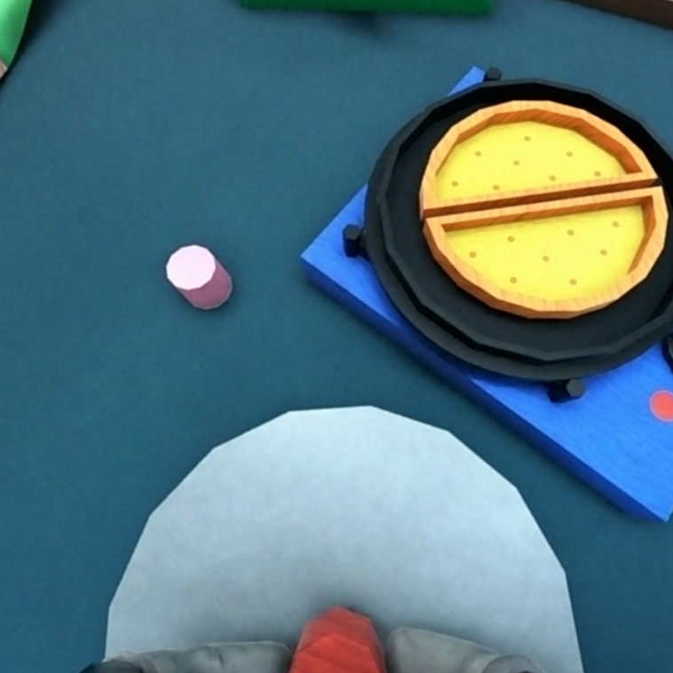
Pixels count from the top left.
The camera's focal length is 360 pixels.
1. I'm wondering how far the pink cylinder seen at (190, 262) is from the pancake seen at (512, 239).
A. 8.9 cm
B. 15.7 cm
B
2. Quick one: depth of the pink cylinder seen at (190, 262)?
A. 19.4 cm
B. 39.5 cm
A
3. Quick one: the surface at (359, 53) or the pancake seen at (512, 239), which is farther out from the camera?
A. the surface at (359, 53)
B. the pancake seen at (512, 239)
A
4. Does the surface at (480, 484) appear closer to the camera than the surface at (365, 390) in this picture?
A. Yes
B. No
A
5. Guess how far the surface at (220, 526) is from the lens.
A. 12.5 cm
B. 8.8 cm
C. 6.3 cm
A
6. Give an estimate of the distance between the surface at (480, 484) and the surface at (561, 391).
A. 2.1 cm
B. 6.0 cm
C. 3.5 cm
D. 10.2 cm
B
7. Between the surface at (64, 20) and the surface at (359, 53), what's the distance?
A. 20.6 cm
B. 33.8 cm
C. 55.4 cm
A
